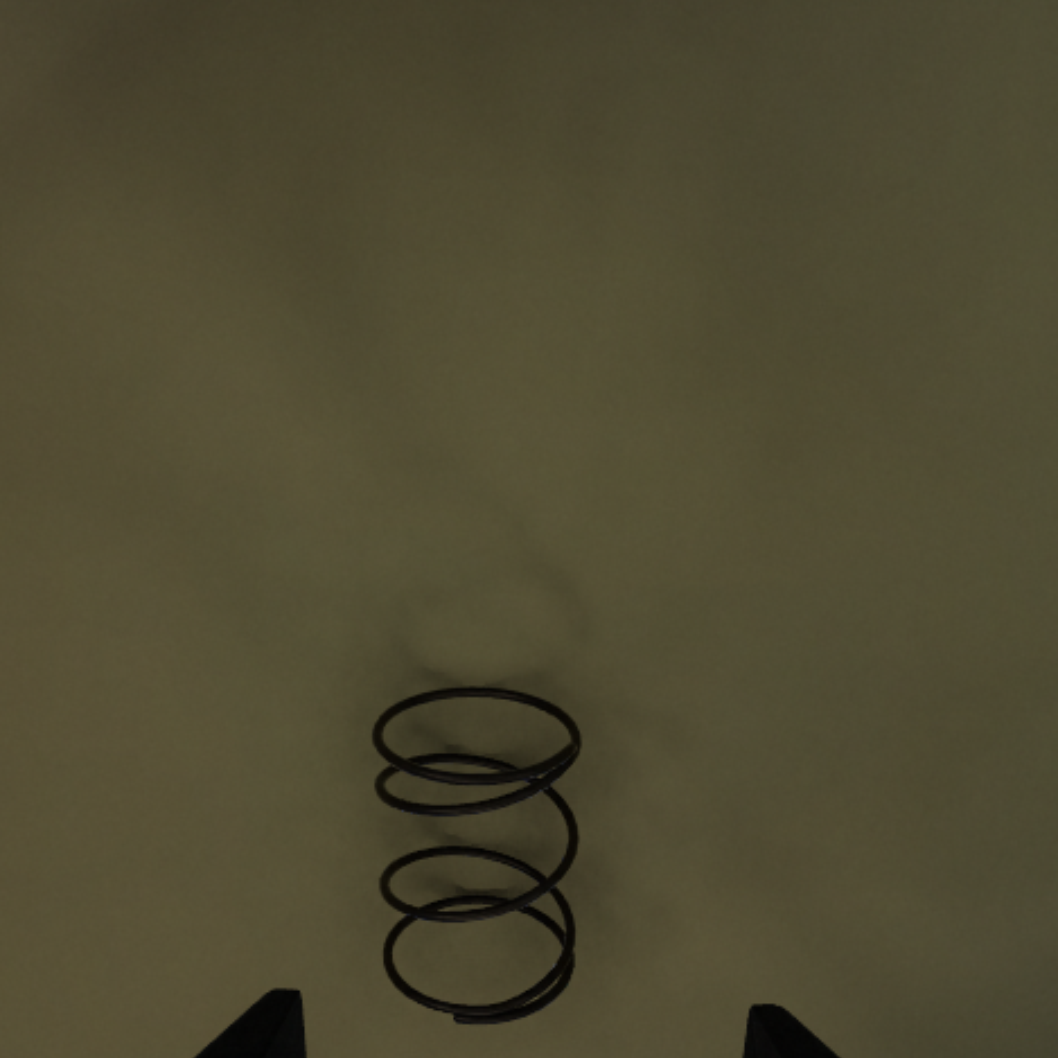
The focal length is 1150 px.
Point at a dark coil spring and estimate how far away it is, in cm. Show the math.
Pixel: (567, 955)
Edges: (477, 686), (477, 1024)
Size in pixels = 1024 - 686 = 338 px
Physical size ≈ 4.7 cm
Distance from the camera = focal length × physical size / size in pixels = 1150 × 4.7 / 338 = 16.0 cm
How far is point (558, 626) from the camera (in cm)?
16.4
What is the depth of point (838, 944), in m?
0.184
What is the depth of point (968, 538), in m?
0.157
